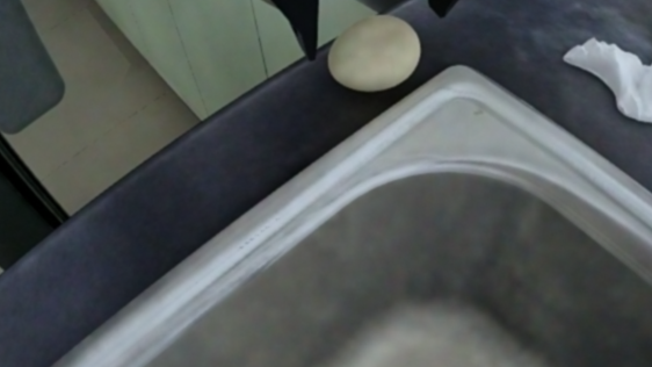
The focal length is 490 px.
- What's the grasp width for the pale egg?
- 51 millimeters
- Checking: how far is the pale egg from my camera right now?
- 259 millimeters
